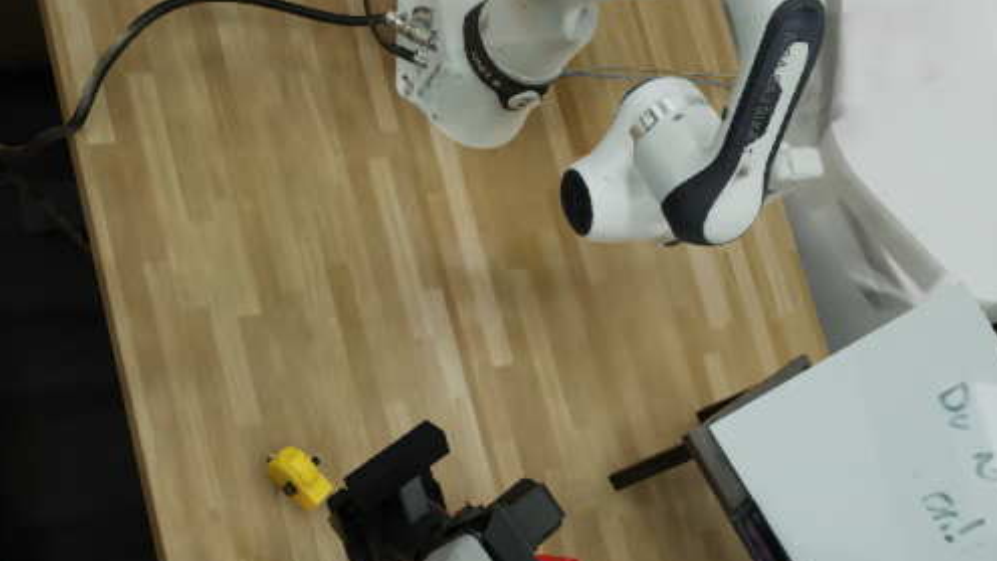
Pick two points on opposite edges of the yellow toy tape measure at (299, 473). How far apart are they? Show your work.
Real span: about 5.0 cm
Edges: (283, 490), (317, 456)
Span in pixels = sqrt((317 - 283)^2 + (490 - 456)^2) = 48 px
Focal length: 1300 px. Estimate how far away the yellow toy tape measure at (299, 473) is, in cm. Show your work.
Depth = focal length * real span / span in pixels = 1300 * 5.0 / 48 = 135.4 cm
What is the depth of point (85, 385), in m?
1.955
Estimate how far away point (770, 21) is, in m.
1.094
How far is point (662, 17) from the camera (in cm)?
178.8
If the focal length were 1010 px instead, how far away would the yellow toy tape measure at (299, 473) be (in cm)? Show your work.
Depth = focal length * real span / span in pixels = 1010 * 5.0 / 48 = 105.2 cm
